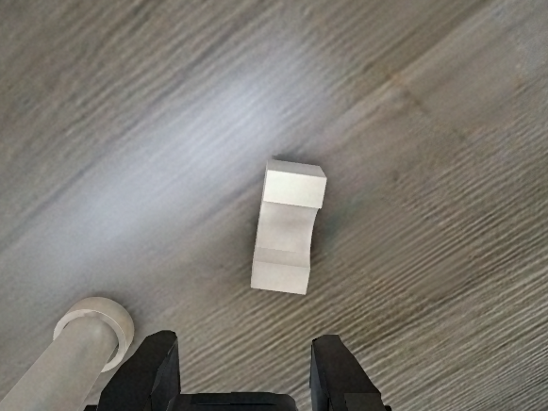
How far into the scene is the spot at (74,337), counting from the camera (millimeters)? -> Approximately 201 millimeters.
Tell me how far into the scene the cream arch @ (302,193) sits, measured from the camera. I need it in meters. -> Approximately 0.189 meters.
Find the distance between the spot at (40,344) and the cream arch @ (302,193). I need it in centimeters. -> Approximately 18.8 centimeters.
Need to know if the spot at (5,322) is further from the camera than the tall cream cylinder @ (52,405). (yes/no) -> Yes.
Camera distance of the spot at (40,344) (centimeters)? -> Approximately 24.2 centimeters.
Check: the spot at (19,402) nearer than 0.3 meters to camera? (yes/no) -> Yes.
